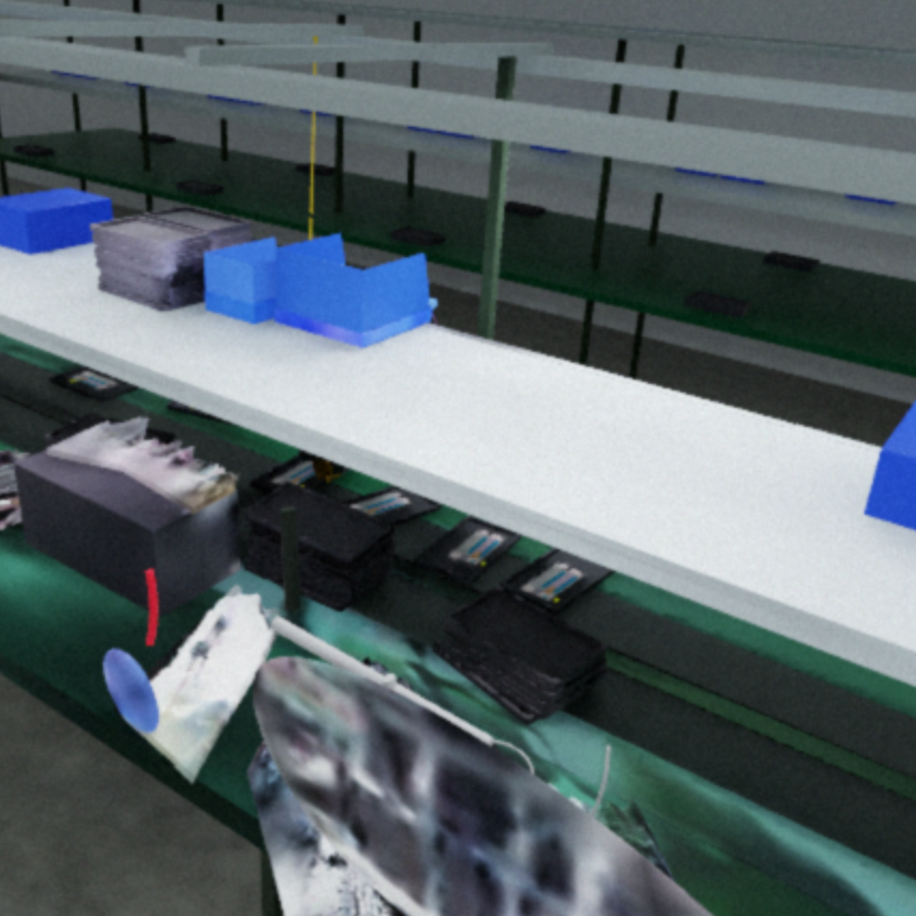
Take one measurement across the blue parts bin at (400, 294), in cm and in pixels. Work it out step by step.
Physical size: about 37.2 cm
Edge pixels: (277, 274), (433, 310)
Size in pixels = sqrt((433 - 277)^2 + (310 - 274)^2) = 160 px
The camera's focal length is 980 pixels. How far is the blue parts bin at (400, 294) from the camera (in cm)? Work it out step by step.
Distance = focal length * physical size / size in pixels = 980 * 37.2 / 160 = 227.8 cm
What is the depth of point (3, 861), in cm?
232.6
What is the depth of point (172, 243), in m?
2.257
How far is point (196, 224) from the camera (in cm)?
256.0
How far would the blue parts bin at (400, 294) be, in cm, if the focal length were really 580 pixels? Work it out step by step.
Distance = focal length * physical size / size in pixels = 580 * 37.2 / 160 = 134.8 cm
